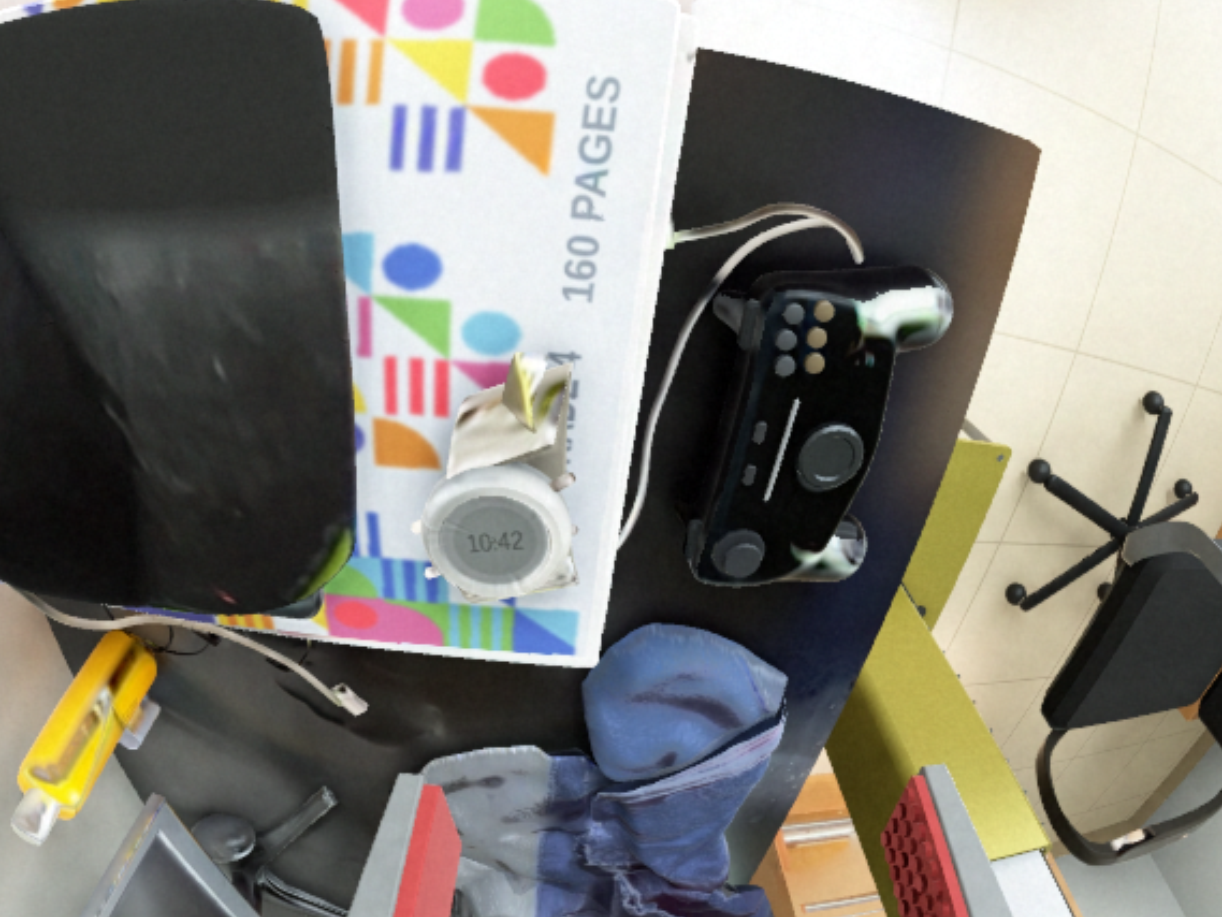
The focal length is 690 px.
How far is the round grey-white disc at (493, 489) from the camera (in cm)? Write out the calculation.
True size ~ 5.7 cm
Endpoints: (491, 388), (497, 598)
Size in pixels = sqrt((497 - 491)**2 + (598 - 388)**2) = 210 px
Depth = focal length * true size / size in pixels = 690 * 5.7 / 210 = 18.7 cm
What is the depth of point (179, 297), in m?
0.146
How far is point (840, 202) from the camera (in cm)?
27.1
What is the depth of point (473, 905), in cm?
49.8
